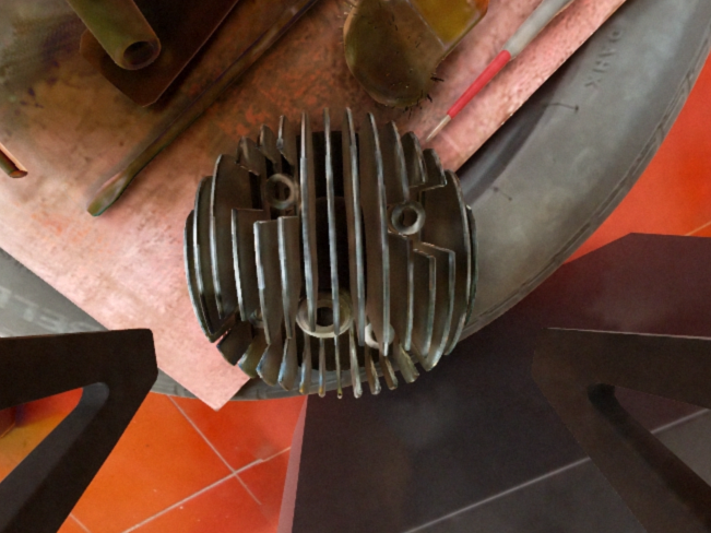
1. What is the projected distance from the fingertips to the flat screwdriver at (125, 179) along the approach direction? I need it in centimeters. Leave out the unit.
8.2
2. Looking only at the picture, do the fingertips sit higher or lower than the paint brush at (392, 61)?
lower
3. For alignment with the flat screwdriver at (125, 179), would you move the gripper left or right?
left
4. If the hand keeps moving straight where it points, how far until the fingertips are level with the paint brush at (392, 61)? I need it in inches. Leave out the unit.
2.2
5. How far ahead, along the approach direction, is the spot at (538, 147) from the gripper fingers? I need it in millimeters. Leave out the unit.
106
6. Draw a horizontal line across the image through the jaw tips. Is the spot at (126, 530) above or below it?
below
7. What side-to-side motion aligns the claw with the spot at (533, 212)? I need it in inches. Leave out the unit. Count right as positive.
4.7
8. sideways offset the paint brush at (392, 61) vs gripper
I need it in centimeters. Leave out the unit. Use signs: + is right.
2.1
